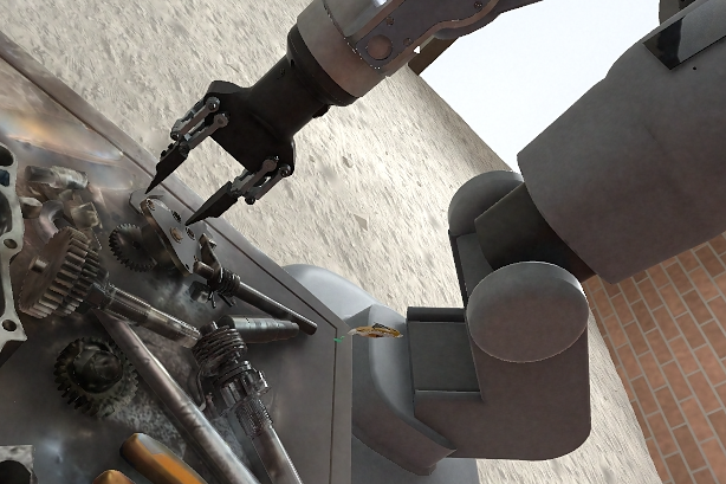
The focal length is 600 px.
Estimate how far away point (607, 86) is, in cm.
69.7
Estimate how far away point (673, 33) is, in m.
0.645
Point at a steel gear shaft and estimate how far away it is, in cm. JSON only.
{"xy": [67, 282], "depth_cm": 37.0}
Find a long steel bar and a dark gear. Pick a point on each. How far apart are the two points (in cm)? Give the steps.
Long steel bar: at (219, 449), depth ≈ 42.8 cm
Dark gear: at (85, 380), depth ≈ 39.0 cm
Offset across the image ≈ 9.8 cm
Depth offset = 42.8 - 39.0 = 3.8 cm
Distance = √(offset across the image² + depth offset²) = √(9.8² + 3.8²) = 10.5 cm
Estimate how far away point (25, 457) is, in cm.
27.9
